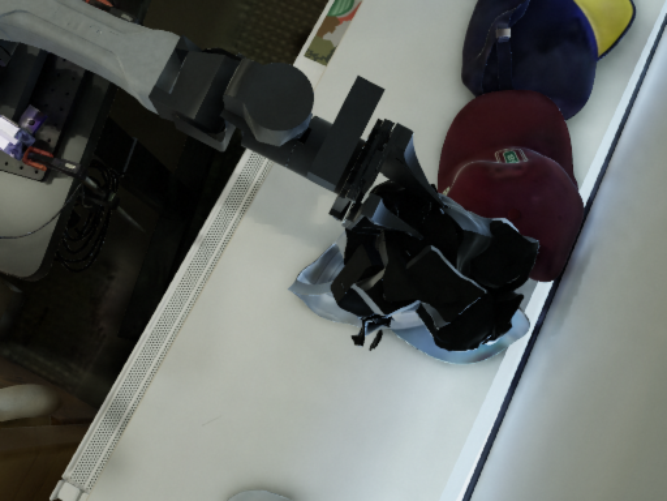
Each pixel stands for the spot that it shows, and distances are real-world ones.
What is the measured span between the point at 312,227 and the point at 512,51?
1.196ft

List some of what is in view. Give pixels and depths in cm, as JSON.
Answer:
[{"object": "black cloth", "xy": [489, 270], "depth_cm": 72.6}]

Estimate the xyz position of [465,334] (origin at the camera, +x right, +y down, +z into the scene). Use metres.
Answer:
(0.137, 0.087, 0.706)

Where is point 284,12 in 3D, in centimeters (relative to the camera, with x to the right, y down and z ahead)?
(-13.4, -65.1, 186.1)

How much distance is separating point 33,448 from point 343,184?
0.826m

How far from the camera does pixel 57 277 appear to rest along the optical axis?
1769 mm

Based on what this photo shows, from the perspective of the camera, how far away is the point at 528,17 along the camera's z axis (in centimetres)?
93.5

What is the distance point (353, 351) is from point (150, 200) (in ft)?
2.498

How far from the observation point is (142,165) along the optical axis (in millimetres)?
1362

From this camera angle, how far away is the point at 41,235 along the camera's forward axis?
3.236 feet

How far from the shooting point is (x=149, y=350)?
107.3 centimetres

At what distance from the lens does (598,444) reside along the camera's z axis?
392 mm

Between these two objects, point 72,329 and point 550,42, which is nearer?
point 550,42

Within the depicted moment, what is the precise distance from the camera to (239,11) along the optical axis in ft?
6.157

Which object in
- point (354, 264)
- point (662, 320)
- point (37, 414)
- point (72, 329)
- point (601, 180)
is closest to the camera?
point (662, 320)

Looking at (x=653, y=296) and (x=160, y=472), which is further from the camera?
(x=160, y=472)

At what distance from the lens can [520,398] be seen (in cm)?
73.4

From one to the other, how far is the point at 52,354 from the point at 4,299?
181 millimetres
